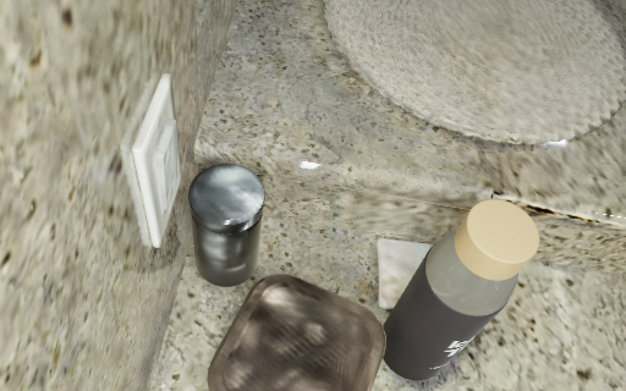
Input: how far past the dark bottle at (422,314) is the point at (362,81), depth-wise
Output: 162 mm
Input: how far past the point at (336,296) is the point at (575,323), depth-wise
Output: 93 mm
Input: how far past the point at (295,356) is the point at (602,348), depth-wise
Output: 112 mm
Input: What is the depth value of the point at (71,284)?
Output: 273 mm
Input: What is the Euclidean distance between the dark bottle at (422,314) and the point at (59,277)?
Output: 286 mm
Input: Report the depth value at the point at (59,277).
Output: 257 mm
